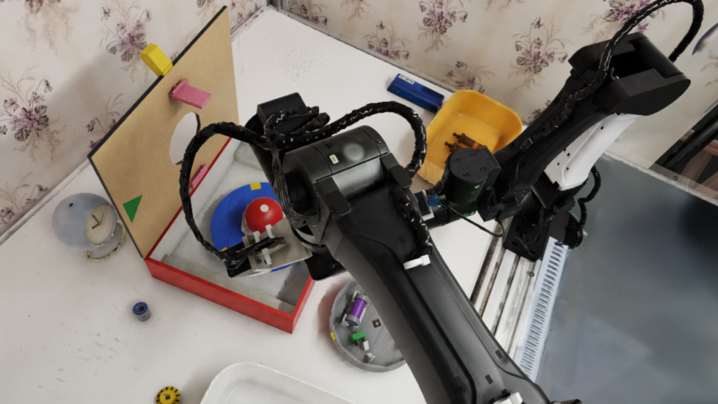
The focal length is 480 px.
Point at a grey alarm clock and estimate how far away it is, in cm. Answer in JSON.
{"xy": [69, 219], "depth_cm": 70.3}
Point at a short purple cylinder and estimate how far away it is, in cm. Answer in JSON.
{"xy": [359, 305], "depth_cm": 74.8}
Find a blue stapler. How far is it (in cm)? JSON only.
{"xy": [400, 82], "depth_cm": 105.8}
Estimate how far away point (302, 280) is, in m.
0.801
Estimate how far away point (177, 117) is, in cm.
65.1
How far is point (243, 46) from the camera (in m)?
1.089
